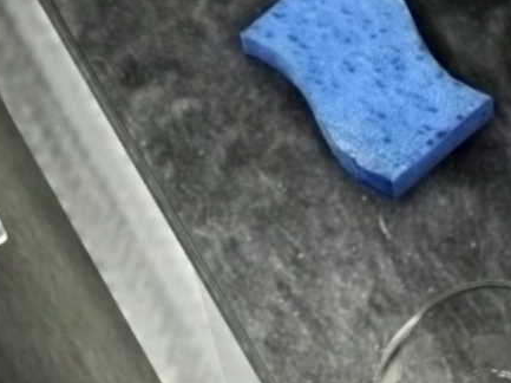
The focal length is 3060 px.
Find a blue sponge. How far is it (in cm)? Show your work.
Pixel: (360, 108)
Edge pixels: (315, 119), (418, 30)
Size in pixels = √((418 − 315)² + (119 − 30)²) = 136 px
True size ≈ 6.9 cm
Distance from the camera = focal length × true size ÷ size in pixels = 3060 × 6.9 ÷ 136 = 155.2 cm
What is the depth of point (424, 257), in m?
1.53
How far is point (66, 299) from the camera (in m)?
2.50
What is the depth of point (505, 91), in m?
1.56
